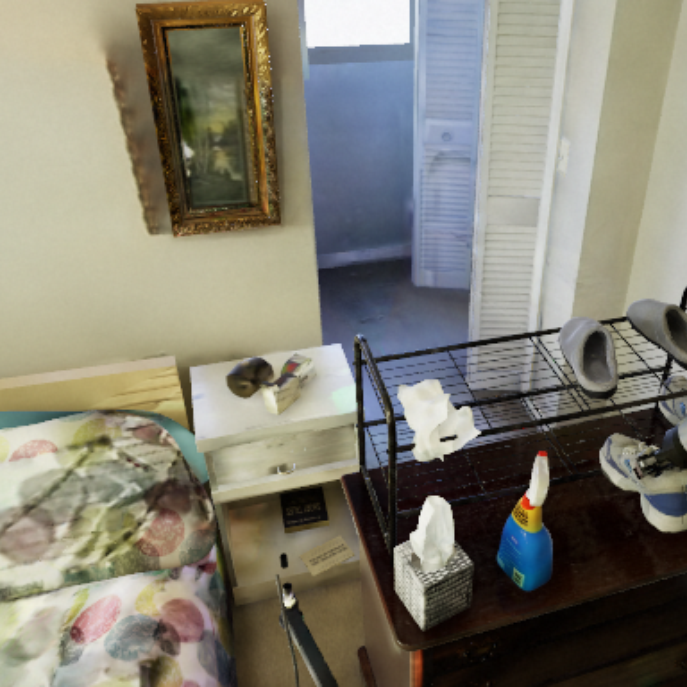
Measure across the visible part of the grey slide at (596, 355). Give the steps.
Real size: about 10.2 cm
Endpoints: (567, 363), (615, 351)
Apparent size = sqrt((615 - 567)^2 + (363 - 351)^2) = 49 px
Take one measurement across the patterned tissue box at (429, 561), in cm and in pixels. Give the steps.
Real size: about 14.6 cm
Endpoints: (395, 575), (462, 549)
Apparent size = sqrt((462 - 395)^2 + (575 - 549)^2) = 72 px
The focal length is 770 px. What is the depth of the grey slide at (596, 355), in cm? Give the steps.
Distance = focal length * real size / apparent size = 770 * 10.2 / 49 = 160.3 cm
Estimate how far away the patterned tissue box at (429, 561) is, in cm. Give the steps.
Distance = focal length * real size / apparent size = 770 * 14.6 / 72 = 156.1 cm
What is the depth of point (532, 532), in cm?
148.5
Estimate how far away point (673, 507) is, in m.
1.314
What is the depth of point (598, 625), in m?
1.645
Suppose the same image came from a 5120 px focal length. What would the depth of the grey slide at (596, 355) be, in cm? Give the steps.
Distance = focal length * real size / apparent size = 5120 * 10.2 / 49 = 1065.8 cm
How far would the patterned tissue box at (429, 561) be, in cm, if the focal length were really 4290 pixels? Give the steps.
Distance = focal length * real size / apparent size = 4290 * 14.6 / 72 = 869.9 cm
